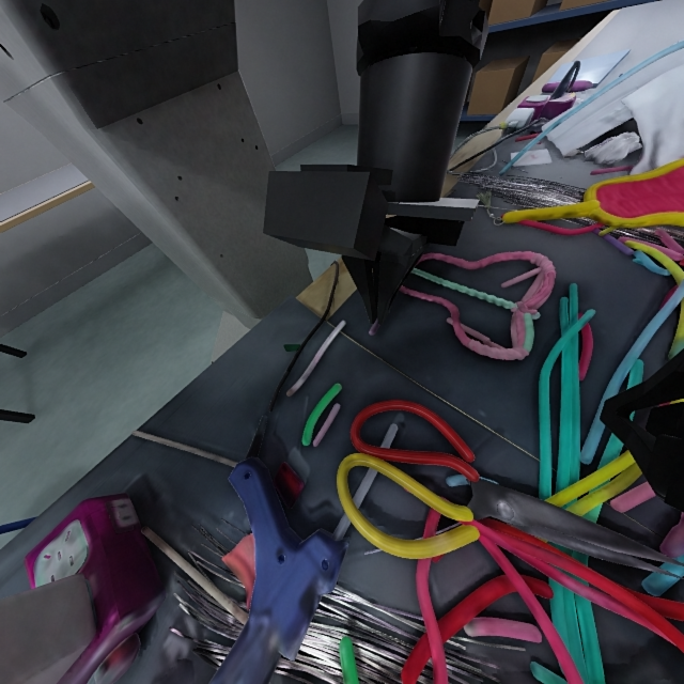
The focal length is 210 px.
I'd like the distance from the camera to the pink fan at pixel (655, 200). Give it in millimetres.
254
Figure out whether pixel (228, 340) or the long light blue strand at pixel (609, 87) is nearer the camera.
long light blue strand at pixel (609, 87)
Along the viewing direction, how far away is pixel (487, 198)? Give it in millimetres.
340
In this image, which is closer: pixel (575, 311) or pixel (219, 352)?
pixel (575, 311)
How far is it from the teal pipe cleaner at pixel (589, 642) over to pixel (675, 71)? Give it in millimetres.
659
